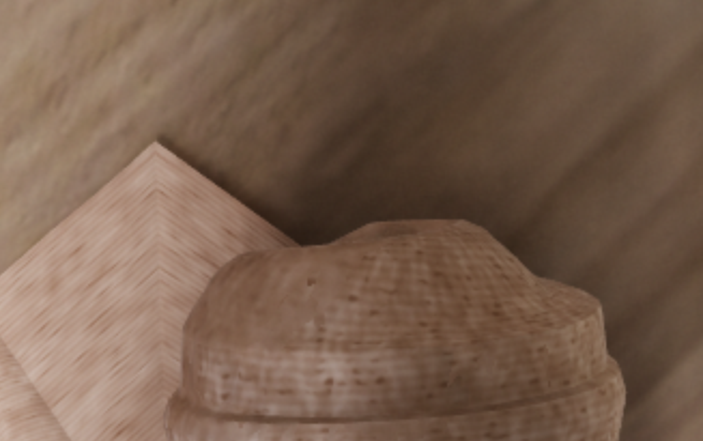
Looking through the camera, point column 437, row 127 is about 18.7 cm away.
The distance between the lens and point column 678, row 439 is 18.9 cm.
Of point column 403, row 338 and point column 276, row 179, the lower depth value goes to point column 403, row 338.
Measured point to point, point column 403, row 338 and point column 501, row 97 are 6.2 cm apart.
